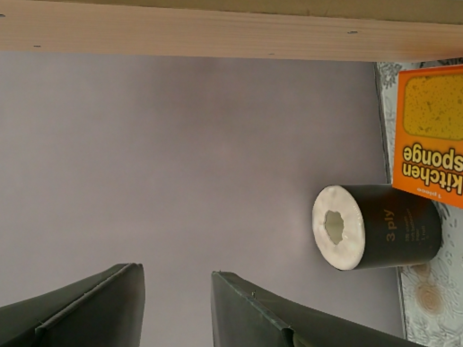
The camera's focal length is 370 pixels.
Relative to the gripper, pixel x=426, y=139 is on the right.
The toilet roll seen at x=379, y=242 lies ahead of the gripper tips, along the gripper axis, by 230 millimetres.
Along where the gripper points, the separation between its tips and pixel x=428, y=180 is 256 millimetres.
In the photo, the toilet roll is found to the right of the gripper.
